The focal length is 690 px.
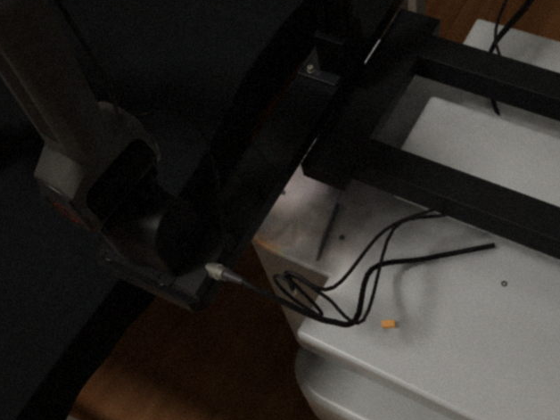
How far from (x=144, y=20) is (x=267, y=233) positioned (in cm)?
35.9

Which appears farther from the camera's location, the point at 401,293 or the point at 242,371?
the point at 242,371

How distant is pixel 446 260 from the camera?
859 mm

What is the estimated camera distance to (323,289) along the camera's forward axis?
0.677 metres

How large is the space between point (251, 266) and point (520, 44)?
2.738 ft

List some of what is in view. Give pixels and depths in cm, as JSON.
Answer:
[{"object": "black wires", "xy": [344, 324], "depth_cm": 72.3}]

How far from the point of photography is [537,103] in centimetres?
82.2

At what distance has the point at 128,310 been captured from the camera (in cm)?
84.4

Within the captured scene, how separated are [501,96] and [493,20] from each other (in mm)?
1145

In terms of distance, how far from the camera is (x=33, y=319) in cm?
79.2

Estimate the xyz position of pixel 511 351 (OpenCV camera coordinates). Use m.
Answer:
(0.268, 0.164, 0.787)

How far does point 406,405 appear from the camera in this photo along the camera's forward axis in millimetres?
1178

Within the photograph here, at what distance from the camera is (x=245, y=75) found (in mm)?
925

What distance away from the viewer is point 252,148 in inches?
31.66

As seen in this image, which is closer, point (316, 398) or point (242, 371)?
point (316, 398)

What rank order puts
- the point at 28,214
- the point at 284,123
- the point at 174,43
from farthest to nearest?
the point at 174,43
the point at 28,214
the point at 284,123

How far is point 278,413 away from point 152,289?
2.589 feet

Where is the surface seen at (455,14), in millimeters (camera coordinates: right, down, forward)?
(491, -548, 1914)
